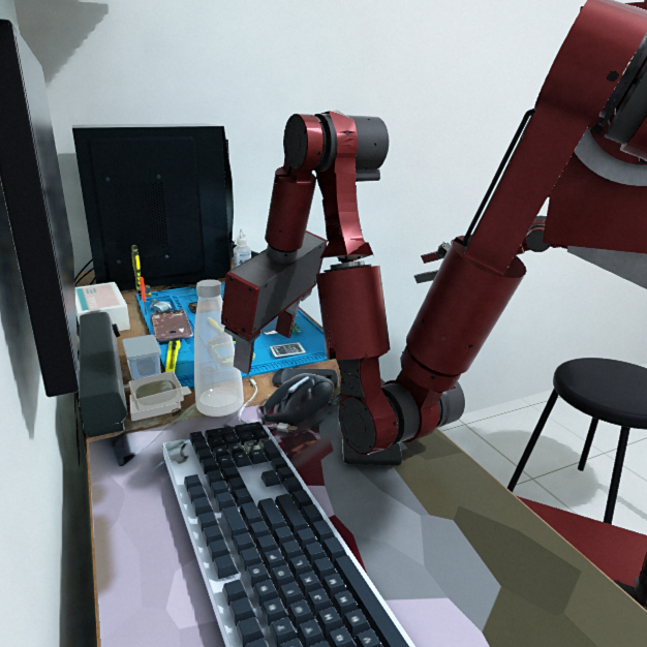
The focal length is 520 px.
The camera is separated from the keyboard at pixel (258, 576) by 17.6 inches.
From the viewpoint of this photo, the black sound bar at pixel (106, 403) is 26.4 inches away.
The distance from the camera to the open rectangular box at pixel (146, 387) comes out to 29.3 inches.
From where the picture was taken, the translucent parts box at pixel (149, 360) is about 32.1 inches away.
